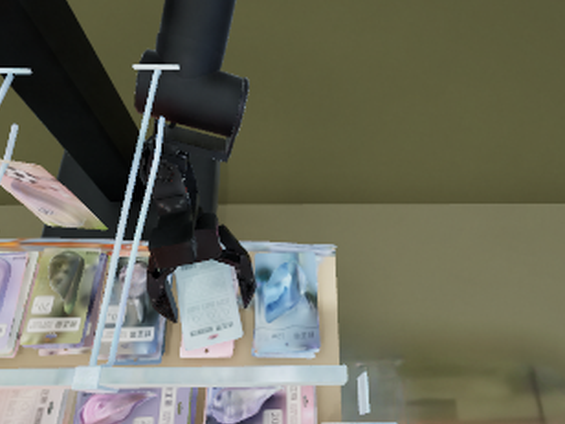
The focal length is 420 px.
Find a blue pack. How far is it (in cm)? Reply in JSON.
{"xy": [294, 292], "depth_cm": 66.6}
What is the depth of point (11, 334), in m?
0.629
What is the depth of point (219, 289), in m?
0.675
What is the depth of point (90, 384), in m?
0.305
